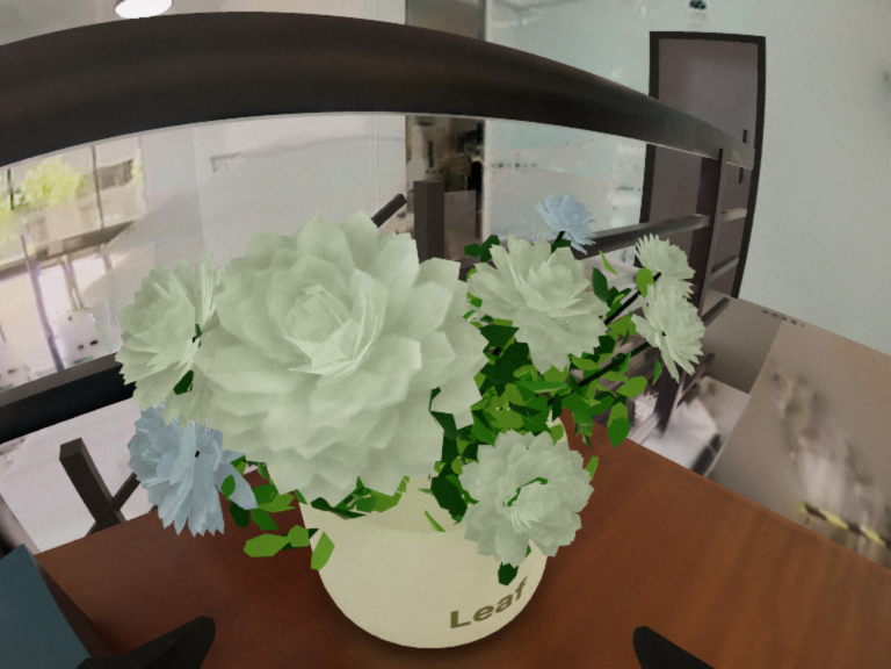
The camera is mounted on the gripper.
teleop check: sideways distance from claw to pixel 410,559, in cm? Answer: Compared with the fingertips, pixel 410,559 sits off to the side by 0.4 cm to the left.
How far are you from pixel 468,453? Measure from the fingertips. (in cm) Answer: Distance from the fingertips to pixel 468,453: 4.7 cm.
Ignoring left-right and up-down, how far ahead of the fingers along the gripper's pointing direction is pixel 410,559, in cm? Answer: In the pointing direction, the distance still to close between the jaws and pixel 410,559 is 2.3 cm.
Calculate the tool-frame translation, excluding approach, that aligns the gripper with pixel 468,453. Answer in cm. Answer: To center pixel 468,453 on the tool axis, the gripper moves 1.2 cm to the right and 3.8 cm up.
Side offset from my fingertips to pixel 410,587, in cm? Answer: The sideways correction needed to align the end effector with pixel 410,587 is 0.5 cm to the left.
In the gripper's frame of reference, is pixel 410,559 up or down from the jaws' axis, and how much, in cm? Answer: In the gripper's frame, pixel 410,559's up/down displacement from the approach line is 0.5 cm up.
